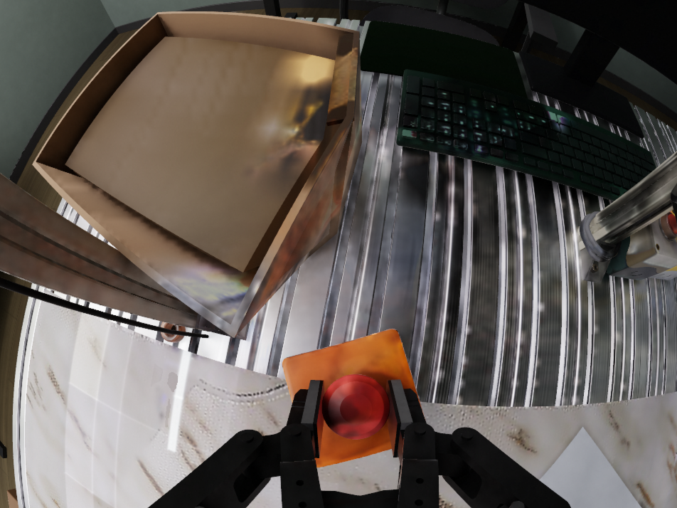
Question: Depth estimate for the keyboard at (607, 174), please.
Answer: approx. 0.289 m

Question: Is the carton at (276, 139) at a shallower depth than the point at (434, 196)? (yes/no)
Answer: yes

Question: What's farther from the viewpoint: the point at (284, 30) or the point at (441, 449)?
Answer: the point at (284, 30)

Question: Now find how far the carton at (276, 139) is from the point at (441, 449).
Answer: approx. 0.182 m

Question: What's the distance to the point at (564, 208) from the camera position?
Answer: approx. 0.298 m

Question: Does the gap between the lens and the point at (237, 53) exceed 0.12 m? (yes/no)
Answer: yes

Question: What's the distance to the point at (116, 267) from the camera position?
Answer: approx. 0.132 m

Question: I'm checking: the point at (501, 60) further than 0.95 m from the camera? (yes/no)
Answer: no

